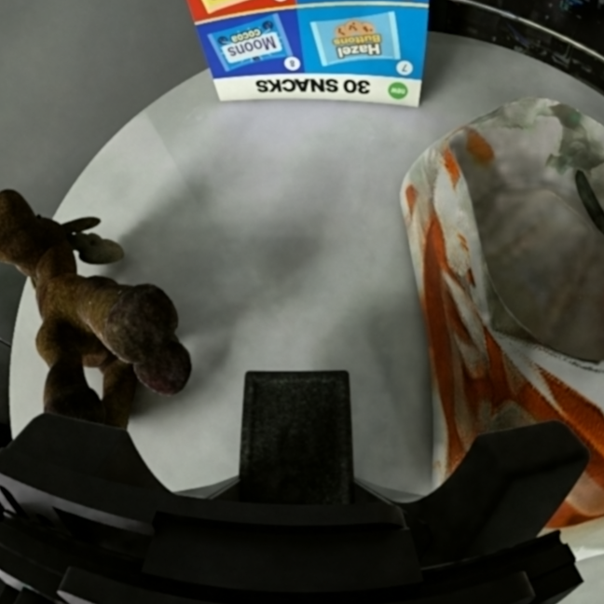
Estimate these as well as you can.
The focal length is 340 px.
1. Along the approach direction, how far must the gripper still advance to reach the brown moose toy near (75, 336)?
About 5.0 centimeters.
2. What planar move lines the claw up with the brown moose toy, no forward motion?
Left by 13.2 centimeters and up by 4.7 centimeters.
